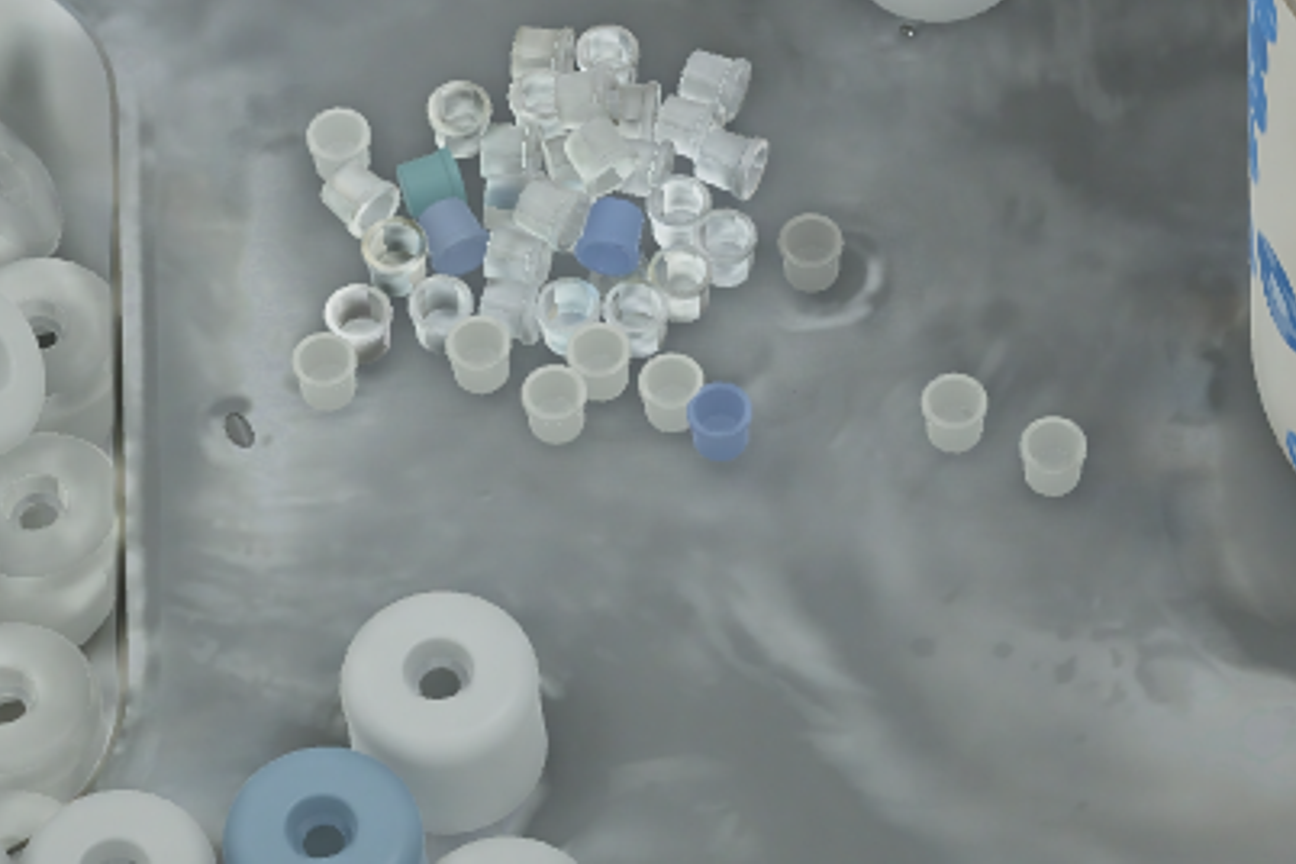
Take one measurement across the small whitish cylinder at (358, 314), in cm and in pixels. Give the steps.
True span ~ 2.4 cm
Endpoints: (336, 290), (388, 347)
Apparent span = sqrt((388 - 336)**2 + (347 - 290)**2) = 77 px
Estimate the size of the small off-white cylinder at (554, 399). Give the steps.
True span ~ 2.4 cm
Endpoints: (554, 365), (554, 444)
Apparent span = 444 - 365 = 79 px
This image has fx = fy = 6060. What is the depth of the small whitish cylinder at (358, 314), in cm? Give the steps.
Depth = focal length * true span / apparent span = 6060 * 2.4 / 77 = 188.9 cm
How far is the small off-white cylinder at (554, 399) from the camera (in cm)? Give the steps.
Depth = focal length * true span / apparent span = 6060 * 2.4 / 79 = 184.1 cm
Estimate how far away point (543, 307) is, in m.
1.85
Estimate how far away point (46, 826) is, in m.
1.72
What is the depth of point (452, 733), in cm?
173.2
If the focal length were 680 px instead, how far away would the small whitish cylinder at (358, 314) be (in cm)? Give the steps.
Depth = focal length * true span / apparent span = 680 * 2.4 / 77 = 21.2 cm
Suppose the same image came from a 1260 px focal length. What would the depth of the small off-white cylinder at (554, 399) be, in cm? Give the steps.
Depth = focal length * true span / apparent span = 1260 * 2.4 / 79 = 38.3 cm
